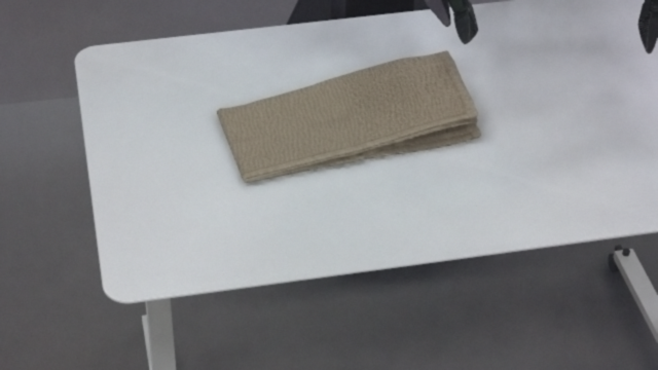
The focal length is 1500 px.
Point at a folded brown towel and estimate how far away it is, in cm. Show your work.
Location: (258, 145)
Edge pixels: (226, 138), (469, 94)
Size in the image = √((469 − 226)² + (138 − 94)²) = 247 px
Real size ≈ 39.7 cm
Distance = focal length × real size / size in the image = 1500 × 39.7 / 247 = 241.1 cm
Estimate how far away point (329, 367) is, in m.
3.06
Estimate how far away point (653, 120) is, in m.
2.44
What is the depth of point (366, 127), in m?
2.38
